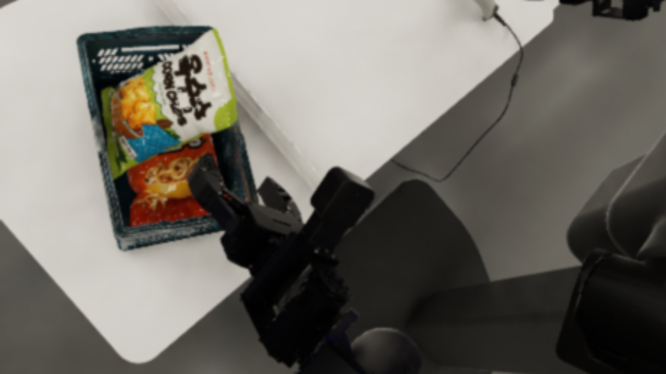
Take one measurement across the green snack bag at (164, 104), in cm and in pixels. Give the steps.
Physical size: about 12.7 cm
Opposite edges: (148, 68), (183, 144)
Apparent size = sqrt((183 - 148)^2 + (144 - 68)^2) = 84 px
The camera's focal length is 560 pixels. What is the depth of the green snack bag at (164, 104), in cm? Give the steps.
Depth = focal length * physical size / apparent size = 560 * 12.7 / 84 = 84.7 cm
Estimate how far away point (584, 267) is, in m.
0.54
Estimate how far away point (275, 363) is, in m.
1.69
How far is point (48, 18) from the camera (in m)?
0.94
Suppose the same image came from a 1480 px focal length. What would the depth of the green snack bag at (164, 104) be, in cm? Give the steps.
Depth = focal length * physical size / apparent size = 1480 * 12.7 / 84 = 223.8 cm
